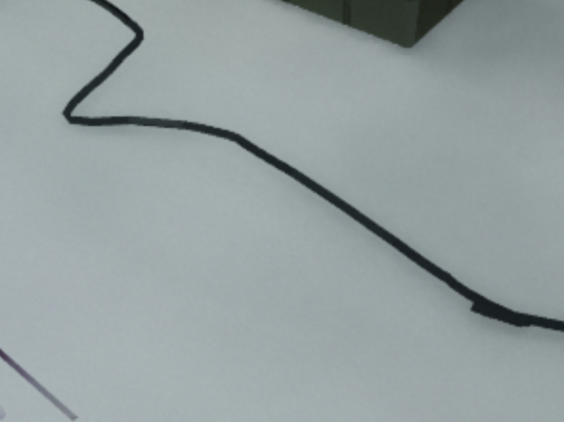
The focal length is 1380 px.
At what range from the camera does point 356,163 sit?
861 millimetres

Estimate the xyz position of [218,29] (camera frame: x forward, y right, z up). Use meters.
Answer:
(0.972, -0.045, 0.128)

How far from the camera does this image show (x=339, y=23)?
0.98 meters

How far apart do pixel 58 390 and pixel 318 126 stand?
0.870 feet

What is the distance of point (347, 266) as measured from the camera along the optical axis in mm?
792

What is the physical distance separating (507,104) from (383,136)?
0.295 feet

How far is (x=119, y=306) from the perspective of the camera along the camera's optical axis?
76.7 centimetres

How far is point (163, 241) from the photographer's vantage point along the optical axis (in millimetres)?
807

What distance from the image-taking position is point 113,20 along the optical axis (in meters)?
0.98

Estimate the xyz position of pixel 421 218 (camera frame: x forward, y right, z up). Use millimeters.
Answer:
(822, 83, -5)

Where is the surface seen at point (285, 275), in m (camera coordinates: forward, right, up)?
(0.786, 0.002, -0.037)

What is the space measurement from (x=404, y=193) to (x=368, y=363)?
0.14m

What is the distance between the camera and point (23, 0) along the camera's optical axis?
1000 millimetres

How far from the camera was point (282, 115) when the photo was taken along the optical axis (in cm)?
89.8

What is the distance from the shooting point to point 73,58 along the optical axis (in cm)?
94.6
